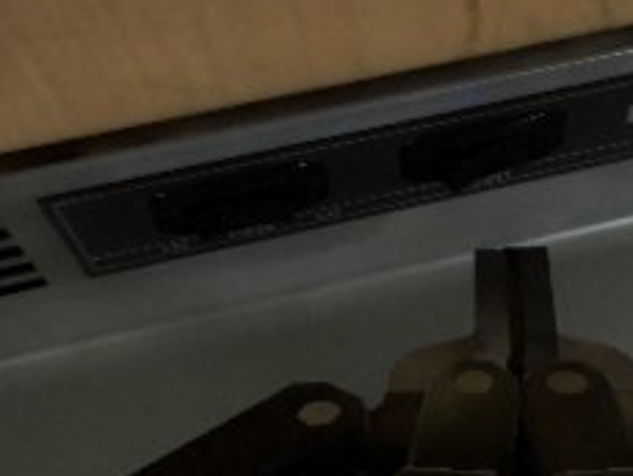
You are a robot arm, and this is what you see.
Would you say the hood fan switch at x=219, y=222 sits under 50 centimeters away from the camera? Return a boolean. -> True
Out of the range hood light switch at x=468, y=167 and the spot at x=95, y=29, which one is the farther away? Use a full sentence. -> Of the range hood light switch at x=468, y=167 and the spot at x=95, y=29, the more remote from the camera is the range hood light switch at x=468, y=167.
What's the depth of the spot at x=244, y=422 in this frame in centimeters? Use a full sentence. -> The spot at x=244, y=422 lies at roughly 13.7 centimeters from the camera.
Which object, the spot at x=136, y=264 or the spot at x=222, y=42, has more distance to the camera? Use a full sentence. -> For the spot at x=136, y=264 versus the spot at x=222, y=42, the deeper object is the spot at x=136, y=264.
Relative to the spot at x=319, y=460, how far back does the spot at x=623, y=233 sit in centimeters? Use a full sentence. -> The range offset of the spot at x=623, y=233 beyond the spot at x=319, y=460 is 10.9 centimeters.
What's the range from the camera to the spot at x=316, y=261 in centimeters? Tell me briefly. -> The scene depth at the spot at x=316, y=261 is 23.5 centimeters.
